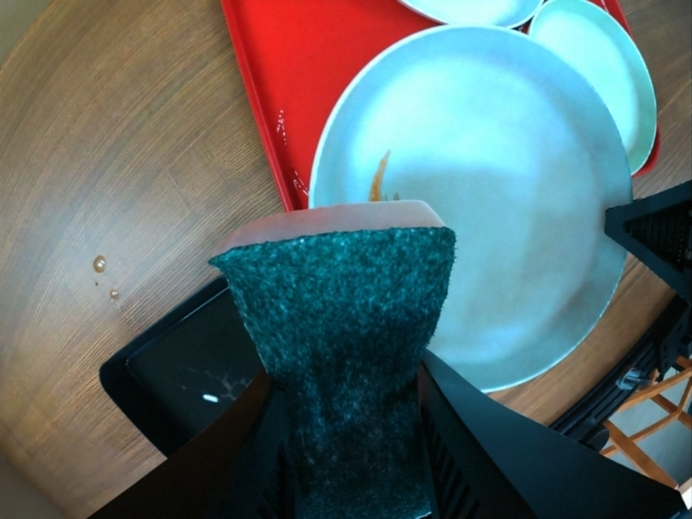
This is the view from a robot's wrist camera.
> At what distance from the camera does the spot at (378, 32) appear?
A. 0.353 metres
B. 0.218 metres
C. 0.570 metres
B.
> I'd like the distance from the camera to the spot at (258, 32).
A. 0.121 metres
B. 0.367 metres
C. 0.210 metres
C.
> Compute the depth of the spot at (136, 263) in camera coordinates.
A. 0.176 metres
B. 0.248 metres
B.
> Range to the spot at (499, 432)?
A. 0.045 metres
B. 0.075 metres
A.
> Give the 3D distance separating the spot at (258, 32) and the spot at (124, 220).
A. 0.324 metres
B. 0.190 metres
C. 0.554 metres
B.
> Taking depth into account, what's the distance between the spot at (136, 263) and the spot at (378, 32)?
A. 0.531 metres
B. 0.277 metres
B.
